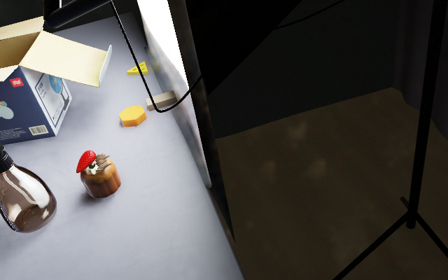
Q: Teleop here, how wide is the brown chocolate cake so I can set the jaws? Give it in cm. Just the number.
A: 5.6
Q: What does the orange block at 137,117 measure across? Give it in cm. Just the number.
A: 4.8
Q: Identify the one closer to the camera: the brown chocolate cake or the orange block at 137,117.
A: brown chocolate cake
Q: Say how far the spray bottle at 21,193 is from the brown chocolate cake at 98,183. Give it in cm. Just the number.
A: 10.7
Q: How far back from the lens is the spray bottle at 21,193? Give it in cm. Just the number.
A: 62.4
